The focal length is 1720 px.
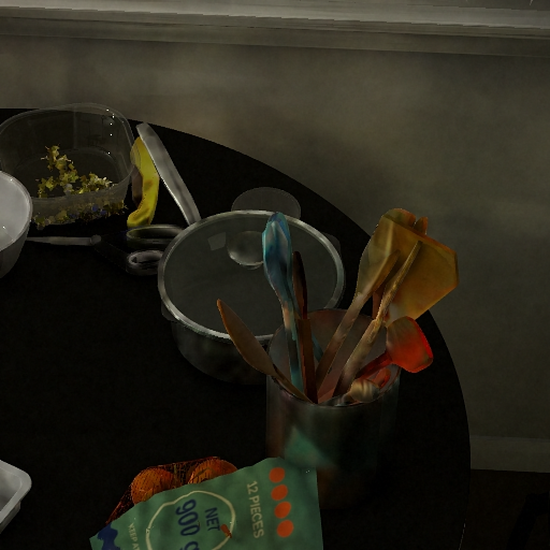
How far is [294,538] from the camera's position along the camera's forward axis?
1.66m

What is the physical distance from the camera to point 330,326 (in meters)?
1.75

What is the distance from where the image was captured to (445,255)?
5.396ft

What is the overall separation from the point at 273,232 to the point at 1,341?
41.0 centimetres

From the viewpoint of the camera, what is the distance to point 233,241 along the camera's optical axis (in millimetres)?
1841

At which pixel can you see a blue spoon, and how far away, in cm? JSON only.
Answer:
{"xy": [288, 306], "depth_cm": 170.4}

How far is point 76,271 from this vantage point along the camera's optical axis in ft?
6.53

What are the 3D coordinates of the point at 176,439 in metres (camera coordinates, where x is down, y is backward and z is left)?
(0.173, -1.813, 0.103)

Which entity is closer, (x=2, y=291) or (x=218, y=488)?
(x=218, y=488)

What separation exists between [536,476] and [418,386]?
904mm

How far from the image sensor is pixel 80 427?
182.4cm

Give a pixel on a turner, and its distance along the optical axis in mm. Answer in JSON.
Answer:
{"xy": [345, 375], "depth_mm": 1725}

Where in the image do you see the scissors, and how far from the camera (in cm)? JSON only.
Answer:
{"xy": [125, 262], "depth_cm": 198.3}

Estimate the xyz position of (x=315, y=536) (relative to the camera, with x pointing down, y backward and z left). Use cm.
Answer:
(25.2, -165.9, -3.9)

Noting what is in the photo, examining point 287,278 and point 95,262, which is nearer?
point 287,278

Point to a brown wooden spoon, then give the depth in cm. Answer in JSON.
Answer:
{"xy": [244, 339], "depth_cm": 161.8}

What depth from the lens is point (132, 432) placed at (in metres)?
1.82

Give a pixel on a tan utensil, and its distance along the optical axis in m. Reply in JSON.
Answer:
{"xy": [363, 386], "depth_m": 1.578}

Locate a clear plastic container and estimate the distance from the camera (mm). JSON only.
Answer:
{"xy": [85, 146], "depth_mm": 2141}

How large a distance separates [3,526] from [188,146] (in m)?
0.62

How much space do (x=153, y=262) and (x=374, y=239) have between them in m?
0.38

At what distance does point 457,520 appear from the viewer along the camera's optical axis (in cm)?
174.2

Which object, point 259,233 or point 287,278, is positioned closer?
point 287,278
